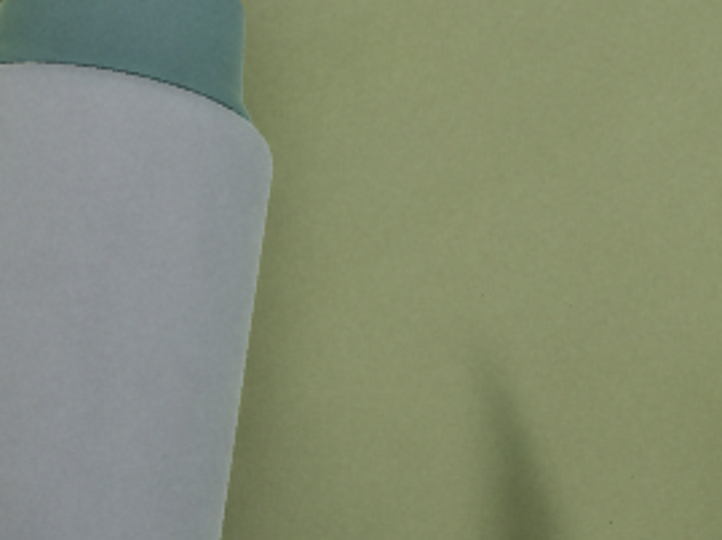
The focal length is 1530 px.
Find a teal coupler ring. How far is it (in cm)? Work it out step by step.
Position in the image: (105, 17)
Opposite edges: (3, 0), (243, 48)
Span in the image = √((243 - 3)² + (48 - 0)²) = 245 px
Actual span ≈ 2.9 cm
Distance from the camera = focal length × actual span / span in the image = 1530 × 2.9 / 245 = 18.1 cm
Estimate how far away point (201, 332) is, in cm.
17.2
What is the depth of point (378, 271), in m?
0.23
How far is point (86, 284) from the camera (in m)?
0.17
